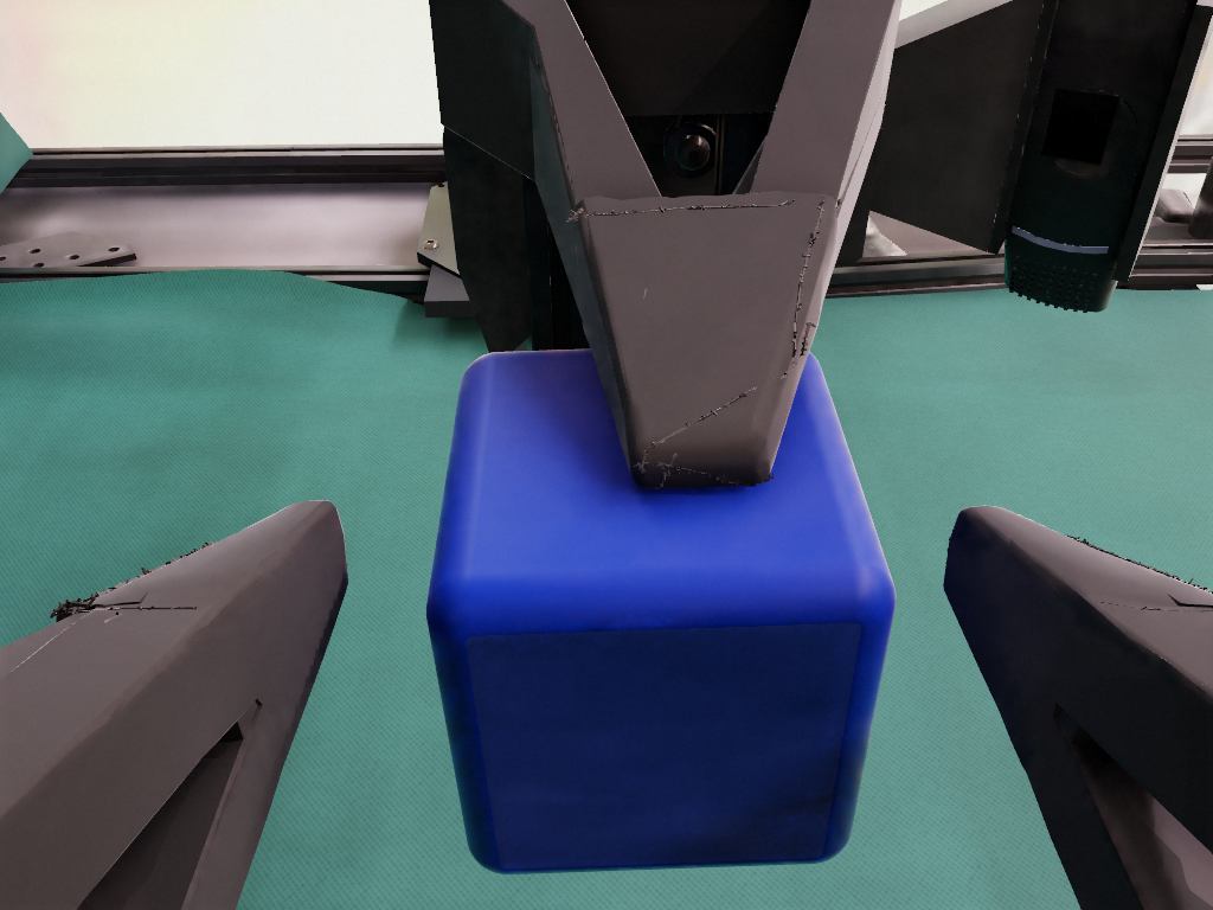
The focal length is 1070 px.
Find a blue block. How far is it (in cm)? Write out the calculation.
Position in the image: (635, 735)
Edges: (426, 615), (895, 599)
Span in pixels = √((895 - 426)² + (615 - 599)²) = 469 px
Real span ≈ 3.8 cm
Distance from the camera = focal length × real span / span in pixels = 1070 × 3.8 / 469 = 8.7 cm
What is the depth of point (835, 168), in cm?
11.2
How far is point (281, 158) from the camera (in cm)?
69.4
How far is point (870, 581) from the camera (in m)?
0.087
